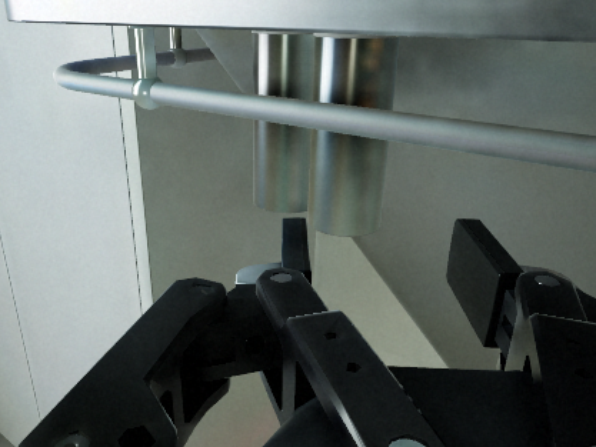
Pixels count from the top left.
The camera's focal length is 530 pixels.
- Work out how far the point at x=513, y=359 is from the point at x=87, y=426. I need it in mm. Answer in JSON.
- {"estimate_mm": 86}
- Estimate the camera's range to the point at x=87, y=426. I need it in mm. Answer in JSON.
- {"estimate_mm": 77}
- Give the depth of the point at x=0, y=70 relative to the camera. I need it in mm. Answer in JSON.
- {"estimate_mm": 567}
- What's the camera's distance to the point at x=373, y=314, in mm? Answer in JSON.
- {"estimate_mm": 800}
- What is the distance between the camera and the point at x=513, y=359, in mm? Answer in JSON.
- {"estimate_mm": 115}
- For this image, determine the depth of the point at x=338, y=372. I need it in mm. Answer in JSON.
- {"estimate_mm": 86}
